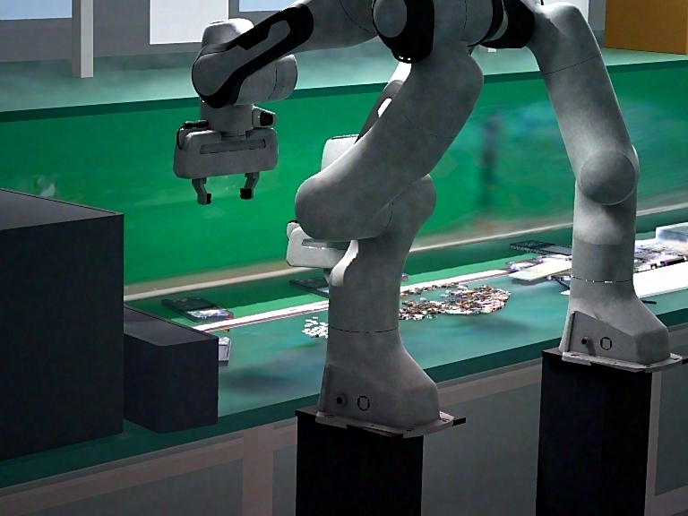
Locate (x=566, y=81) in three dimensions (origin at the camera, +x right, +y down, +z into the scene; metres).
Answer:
(0.383, -0.303, 3.313)

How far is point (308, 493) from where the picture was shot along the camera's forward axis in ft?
9.902

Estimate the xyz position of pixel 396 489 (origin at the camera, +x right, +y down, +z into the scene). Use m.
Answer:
(0.081, 0.360, 2.996)

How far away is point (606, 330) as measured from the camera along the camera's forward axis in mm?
3352

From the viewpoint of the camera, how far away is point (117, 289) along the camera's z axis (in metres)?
2.817

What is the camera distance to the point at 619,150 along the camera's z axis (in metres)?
3.272

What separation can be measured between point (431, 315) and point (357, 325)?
77.8 centimetres

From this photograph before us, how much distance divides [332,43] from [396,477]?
676mm

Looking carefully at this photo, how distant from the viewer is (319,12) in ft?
9.468

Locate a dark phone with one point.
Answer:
(206, 310)

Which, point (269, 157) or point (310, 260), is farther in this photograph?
point (310, 260)

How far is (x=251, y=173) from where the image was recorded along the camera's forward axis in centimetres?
320.9

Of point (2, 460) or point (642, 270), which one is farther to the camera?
point (642, 270)

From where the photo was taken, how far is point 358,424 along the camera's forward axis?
9.554 feet

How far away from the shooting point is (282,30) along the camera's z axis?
2905 millimetres

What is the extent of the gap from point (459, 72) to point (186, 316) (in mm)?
1170

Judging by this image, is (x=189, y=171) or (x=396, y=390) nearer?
(x=396, y=390)

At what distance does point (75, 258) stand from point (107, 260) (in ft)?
0.195

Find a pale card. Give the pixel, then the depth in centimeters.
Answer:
(556, 265), 418.1 centimeters
